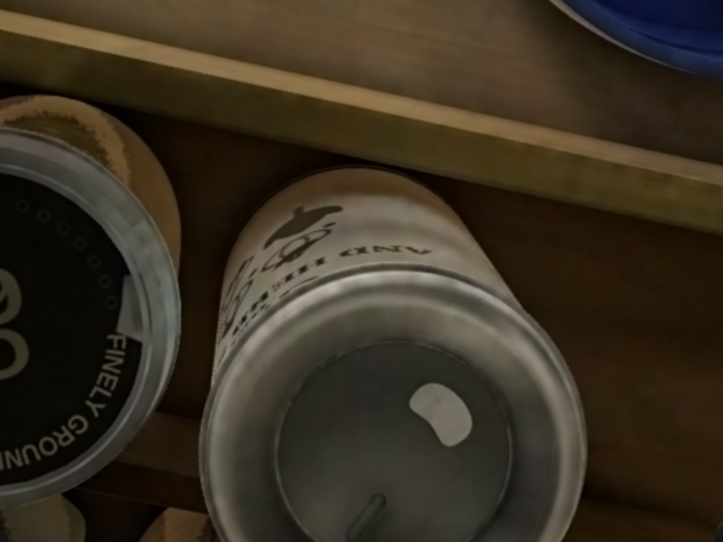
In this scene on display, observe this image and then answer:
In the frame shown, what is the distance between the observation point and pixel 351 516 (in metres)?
0.242

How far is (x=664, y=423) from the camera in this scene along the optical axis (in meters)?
0.353

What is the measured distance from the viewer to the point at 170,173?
0.339 metres

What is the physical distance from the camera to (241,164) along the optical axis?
340mm

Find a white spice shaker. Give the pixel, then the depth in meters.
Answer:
(396, 513), 0.242 meters

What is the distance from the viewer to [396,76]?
348 millimetres

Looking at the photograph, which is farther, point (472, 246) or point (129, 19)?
point (129, 19)

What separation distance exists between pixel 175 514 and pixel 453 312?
0.120m

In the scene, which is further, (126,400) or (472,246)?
(472,246)

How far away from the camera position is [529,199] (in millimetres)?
344

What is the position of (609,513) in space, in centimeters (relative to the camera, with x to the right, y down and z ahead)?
(4.7, 4.6, 34.9)

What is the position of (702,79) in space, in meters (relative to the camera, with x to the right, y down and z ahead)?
(0.065, -0.036, 0.352)

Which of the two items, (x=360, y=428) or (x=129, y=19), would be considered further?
(x=129, y=19)

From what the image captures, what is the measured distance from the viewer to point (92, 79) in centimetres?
29.3

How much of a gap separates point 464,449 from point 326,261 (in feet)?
0.105

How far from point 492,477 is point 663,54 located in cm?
9.2

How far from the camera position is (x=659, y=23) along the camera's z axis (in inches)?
13.57
